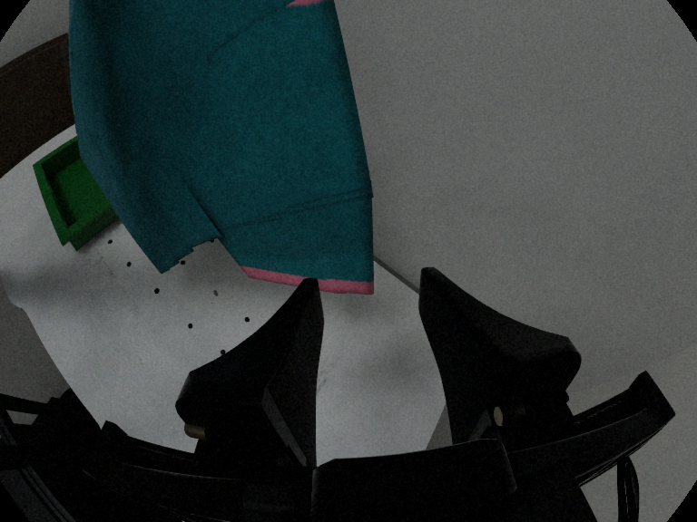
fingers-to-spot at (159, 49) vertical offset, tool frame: Up by 113 mm.
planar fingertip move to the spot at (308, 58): Left by 23 mm, up by 90 mm.
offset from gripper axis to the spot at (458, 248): Right by 192 mm, down by 149 mm.
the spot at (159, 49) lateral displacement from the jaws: Left by 98 mm.
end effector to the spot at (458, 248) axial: 330 mm.
